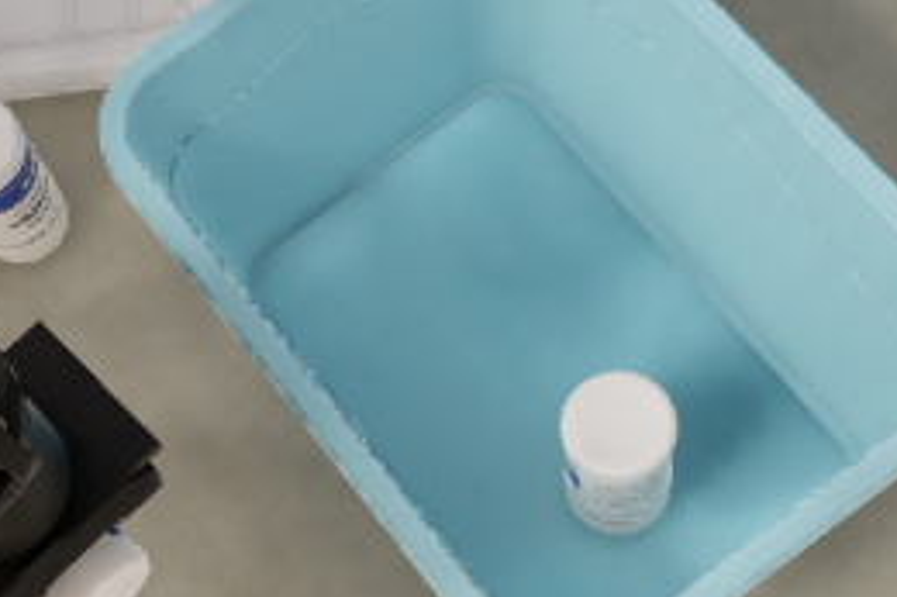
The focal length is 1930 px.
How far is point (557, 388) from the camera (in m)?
0.851
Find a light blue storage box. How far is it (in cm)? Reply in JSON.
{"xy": [398, 267], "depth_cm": 88.2}
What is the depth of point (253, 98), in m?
0.801
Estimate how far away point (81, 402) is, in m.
0.665
